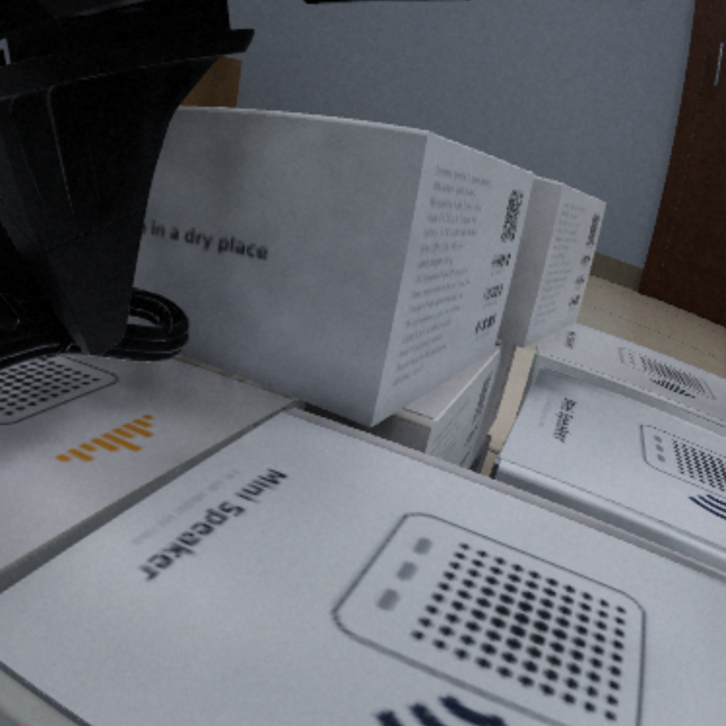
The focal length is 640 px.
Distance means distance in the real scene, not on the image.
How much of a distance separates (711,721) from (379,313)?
0.429ft

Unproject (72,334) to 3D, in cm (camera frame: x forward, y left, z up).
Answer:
(13.5, 6.6, 0.8)

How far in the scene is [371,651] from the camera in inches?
3.94

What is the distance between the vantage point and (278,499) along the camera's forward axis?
140 millimetres

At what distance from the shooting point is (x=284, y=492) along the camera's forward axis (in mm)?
144

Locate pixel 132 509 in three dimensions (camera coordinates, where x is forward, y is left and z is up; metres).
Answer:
(0.125, 0.048, -0.030)

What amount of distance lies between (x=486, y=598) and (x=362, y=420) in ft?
0.26

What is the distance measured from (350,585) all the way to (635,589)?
71mm

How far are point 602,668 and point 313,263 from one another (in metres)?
0.13

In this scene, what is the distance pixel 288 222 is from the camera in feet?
0.61

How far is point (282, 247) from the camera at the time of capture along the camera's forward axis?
189 mm

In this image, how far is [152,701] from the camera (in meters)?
0.08

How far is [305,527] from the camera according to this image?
13.2 cm

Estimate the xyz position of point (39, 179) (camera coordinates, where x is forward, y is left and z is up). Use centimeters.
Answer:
(10.1, 5.6, 3.6)

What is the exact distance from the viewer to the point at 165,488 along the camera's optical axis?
13.5 cm

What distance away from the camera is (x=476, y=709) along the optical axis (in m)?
0.09
